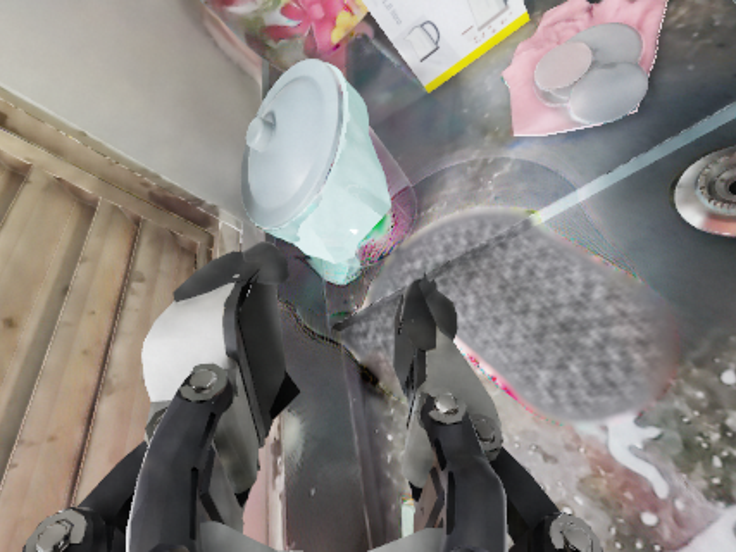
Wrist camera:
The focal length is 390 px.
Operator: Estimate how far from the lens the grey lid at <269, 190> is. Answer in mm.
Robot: Around 408 millimetres
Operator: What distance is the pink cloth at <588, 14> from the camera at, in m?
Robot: Around 0.433 metres
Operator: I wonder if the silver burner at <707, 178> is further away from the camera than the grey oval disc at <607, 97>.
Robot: No
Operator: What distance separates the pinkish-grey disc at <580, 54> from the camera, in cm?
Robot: Around 41.9 centimetres
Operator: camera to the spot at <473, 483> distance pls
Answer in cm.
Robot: Around 6.4 centimetres
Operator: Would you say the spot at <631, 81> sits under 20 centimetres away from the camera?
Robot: No
